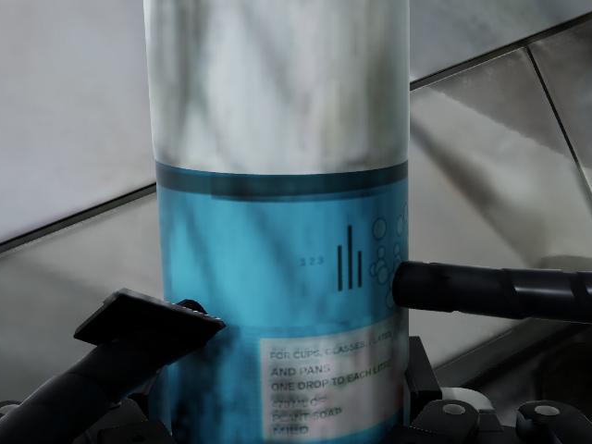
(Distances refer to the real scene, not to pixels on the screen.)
Prompt: Measure pixel x=249, y=421 to pixel x=284, y=410, straight line.
Response: 8 millimetres

Prompt: What distance separates pixel x=249, y=421 from the camera?
A. 117 millimetres
B. 165 millimetres
Response: B

Prompt: Please verify whether the lens is less than 200 millimetres from pixel x=302, y=346.
A. No
B. Yes
Response: B

